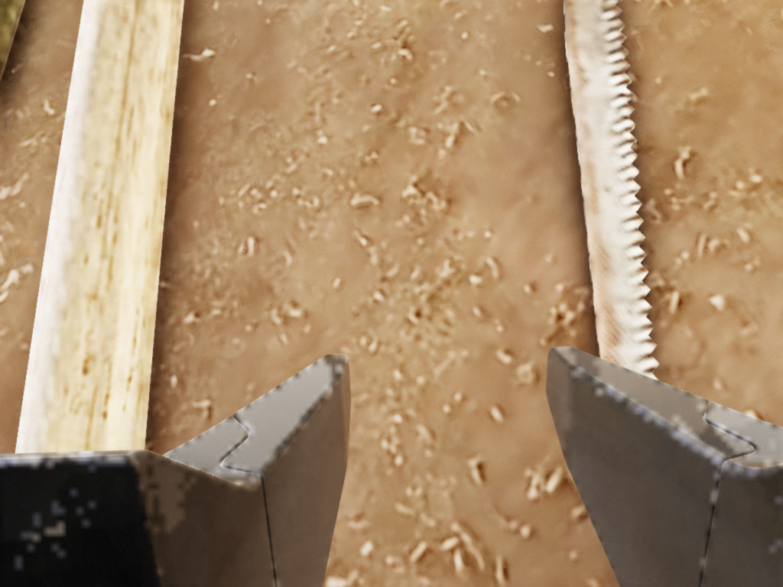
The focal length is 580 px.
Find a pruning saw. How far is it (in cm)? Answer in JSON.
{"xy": [601, 154], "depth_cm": 18.4}
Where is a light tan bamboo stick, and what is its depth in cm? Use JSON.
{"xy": [107, 243], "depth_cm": 17.4}
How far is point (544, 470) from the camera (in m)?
0.166
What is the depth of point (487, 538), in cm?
16.3
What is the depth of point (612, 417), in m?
0.083
